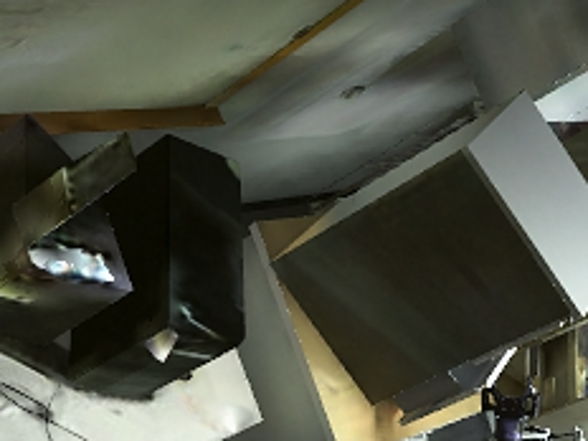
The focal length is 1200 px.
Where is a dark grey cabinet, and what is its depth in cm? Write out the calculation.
Pixel: (449, 282)
Edges: (332, 349), (584, 181)
Apparent size = sqrt((584 - 332)^2 + (349 - 181)^2) = 303 px
Actual size: about 76.5 cm
Depth = focal length * actual size / apparent size = 1200 * 76.5 / 303 = 303.0 cm
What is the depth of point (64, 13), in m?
2.231
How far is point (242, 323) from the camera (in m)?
2.596
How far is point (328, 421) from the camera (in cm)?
296.0
